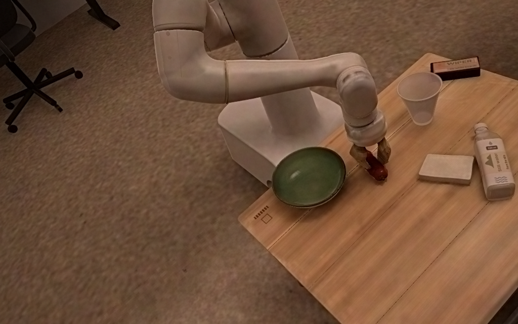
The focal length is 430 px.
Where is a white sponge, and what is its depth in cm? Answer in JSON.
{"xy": [436, 169], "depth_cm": 106.1}
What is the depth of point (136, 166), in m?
2.274
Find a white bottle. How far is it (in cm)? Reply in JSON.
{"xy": [488, 164], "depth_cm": 98.6}
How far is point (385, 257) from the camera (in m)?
0.983
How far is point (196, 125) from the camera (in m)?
2.326
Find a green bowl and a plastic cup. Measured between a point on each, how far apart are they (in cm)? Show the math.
Green bowl: at (326, 175), depth: about 118.1 cm
Plastic cup: at (420, 98), depth: about 119.7 cm
Offset across the image: about 33.6 cm
Depth offset = 119.7 - 118.1 = 1.6 cm
Straight-line distance = sqrt(offset across the image^2 + depth offset^2) = sqrt(33.6^2 + 1.6^2) = 33.6 cm
